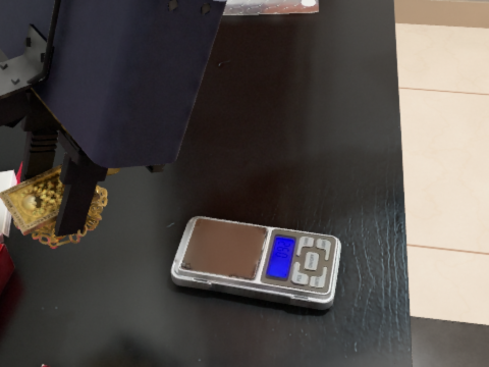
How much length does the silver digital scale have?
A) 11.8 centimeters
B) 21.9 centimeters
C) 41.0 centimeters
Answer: A
